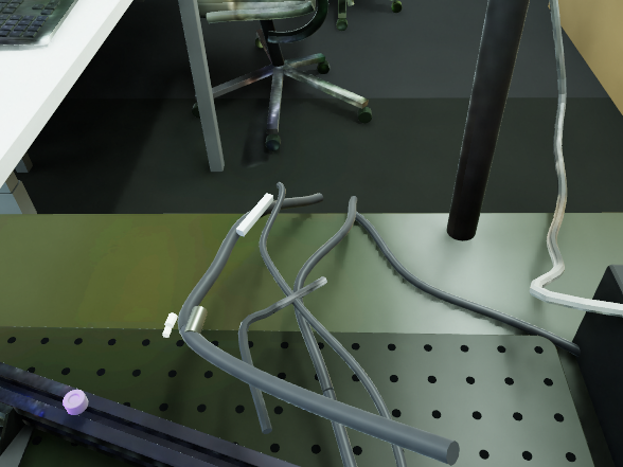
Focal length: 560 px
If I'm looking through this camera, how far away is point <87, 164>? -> 205 centimeters
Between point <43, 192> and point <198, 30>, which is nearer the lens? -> point <198, 30>
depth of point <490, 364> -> 39 centimeters
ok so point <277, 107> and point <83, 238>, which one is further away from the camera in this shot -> point <277, 107>
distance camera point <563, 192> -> 50 centimeters
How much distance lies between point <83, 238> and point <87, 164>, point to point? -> 167 centimeters
